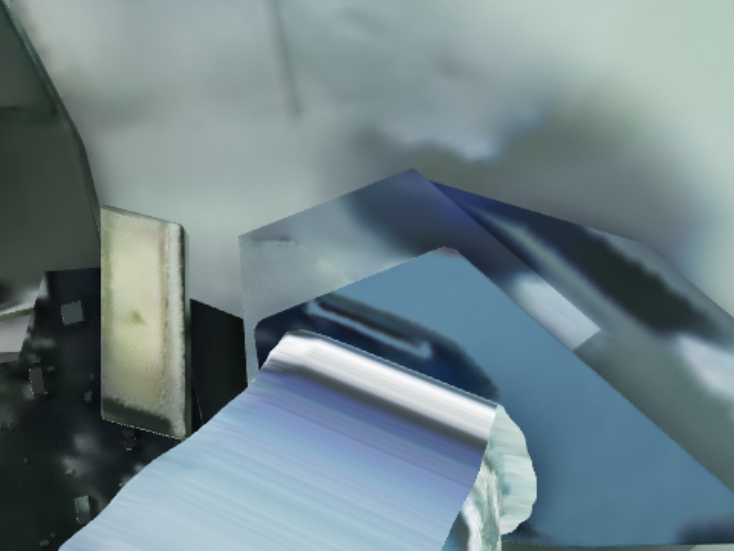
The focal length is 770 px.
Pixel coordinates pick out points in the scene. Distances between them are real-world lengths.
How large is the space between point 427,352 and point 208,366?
7.8cm

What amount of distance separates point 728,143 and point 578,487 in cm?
16.7

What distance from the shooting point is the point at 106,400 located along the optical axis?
0.247 m

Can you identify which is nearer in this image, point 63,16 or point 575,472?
point 575,472

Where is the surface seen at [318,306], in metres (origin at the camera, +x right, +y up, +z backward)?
(-0.016, -0.010, -0.247)

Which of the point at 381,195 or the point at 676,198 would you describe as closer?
the point at 381,195

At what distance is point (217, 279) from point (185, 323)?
58 millimetres

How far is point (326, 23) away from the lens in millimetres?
332

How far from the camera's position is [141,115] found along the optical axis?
326mm

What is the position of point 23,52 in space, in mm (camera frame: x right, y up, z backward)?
(-144, 93, -322)

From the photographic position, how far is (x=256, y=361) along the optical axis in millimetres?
251

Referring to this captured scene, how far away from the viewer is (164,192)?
1.045ft

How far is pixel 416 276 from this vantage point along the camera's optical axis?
24.8 centimetres

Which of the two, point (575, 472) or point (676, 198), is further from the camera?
point (676, 198)

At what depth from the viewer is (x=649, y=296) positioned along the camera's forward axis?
0.933 feet

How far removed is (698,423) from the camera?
27.3 cm

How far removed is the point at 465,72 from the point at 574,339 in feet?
0.439

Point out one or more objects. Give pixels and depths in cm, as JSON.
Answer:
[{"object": "beige rectangular block", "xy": [152, 395], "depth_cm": 24.8}]
